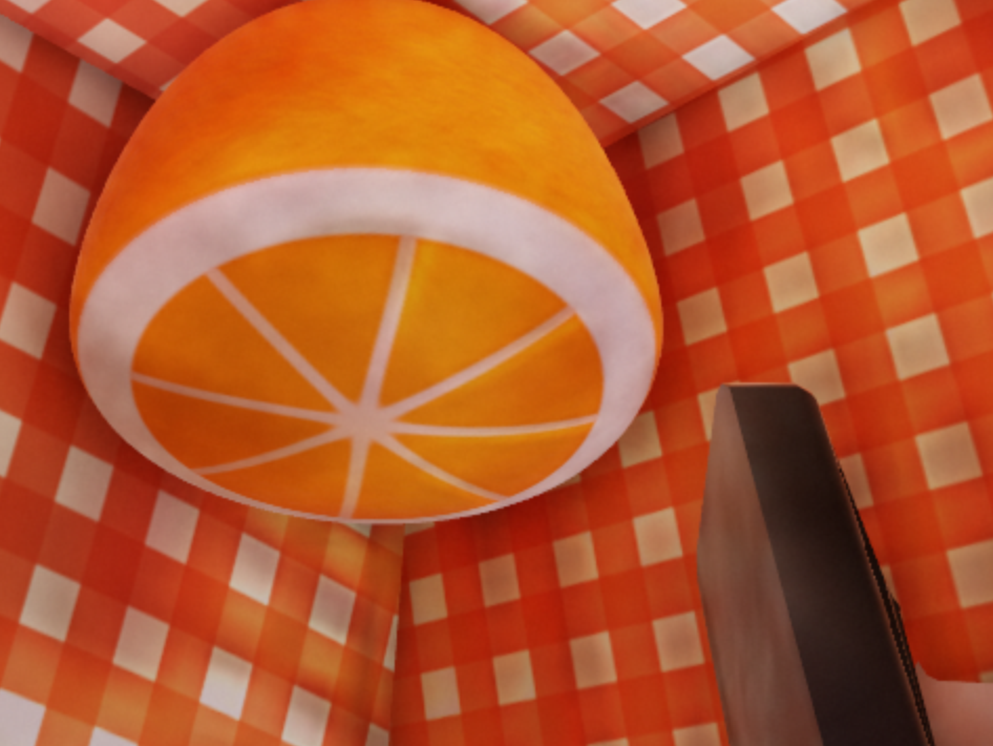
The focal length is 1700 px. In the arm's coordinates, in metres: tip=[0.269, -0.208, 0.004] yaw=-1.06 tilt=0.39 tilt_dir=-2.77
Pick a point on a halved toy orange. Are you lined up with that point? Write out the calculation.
Halved toy orange: at (328, 305)
Going straight down, the gripper lands at: (340, 331)
Offset right in the image ≈ -0.001 m
Offset up in the image ≈ 0.003 m
Image right, in the arm's axes = (cos(yaw), sin(yaw)) = (cos(-1.06), sin(-1.06)) = (0.489, -0.872)
Image up, in the arm's axes = (-sin(yaw), cos(yaw)) = (0.872, 0.489)
Move = offset right · image right + offset up · image up = -0.001 · (0.489, -0.872) + 0.003 · (0.872, 0.489) = (0.002, 0.002) m
New position = tip + move = (0.269, -0.208) + (0.002, 0.002) = (0.271, -0.206) m
Distance to move = √(0.002² + 0.002²) = 0.003 m
Lined up (within 0.02 m)? 0.003 < 0.02, so yes
